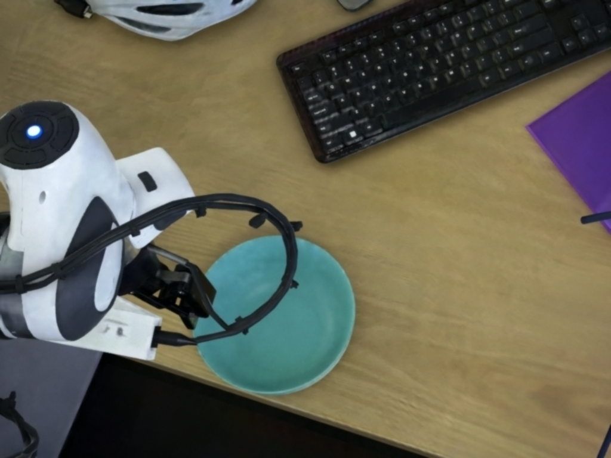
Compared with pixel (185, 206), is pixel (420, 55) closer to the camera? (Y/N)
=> N
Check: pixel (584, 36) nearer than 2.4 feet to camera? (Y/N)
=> N
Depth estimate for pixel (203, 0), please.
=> 5.6 feet
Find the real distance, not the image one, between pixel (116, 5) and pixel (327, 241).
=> 1.2 feet
